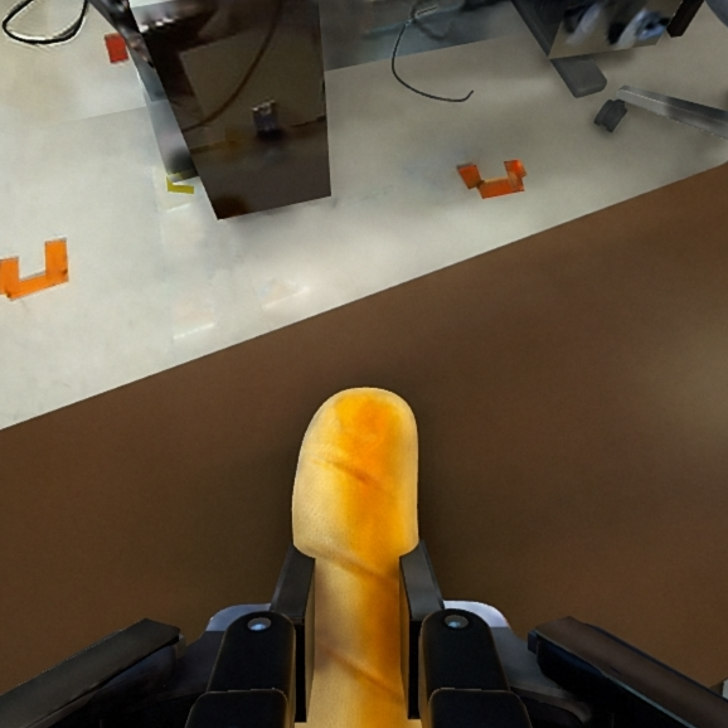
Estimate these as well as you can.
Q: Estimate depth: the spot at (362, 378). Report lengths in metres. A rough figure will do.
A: about 0.17 m
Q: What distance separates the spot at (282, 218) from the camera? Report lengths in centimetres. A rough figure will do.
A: about 117 cm
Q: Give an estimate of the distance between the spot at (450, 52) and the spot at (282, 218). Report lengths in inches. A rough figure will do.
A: about 26 in
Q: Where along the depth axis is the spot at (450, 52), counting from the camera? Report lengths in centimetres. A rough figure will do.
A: about 136 cm
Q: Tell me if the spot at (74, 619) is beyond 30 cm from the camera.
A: nope
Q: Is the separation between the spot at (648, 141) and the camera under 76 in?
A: yep
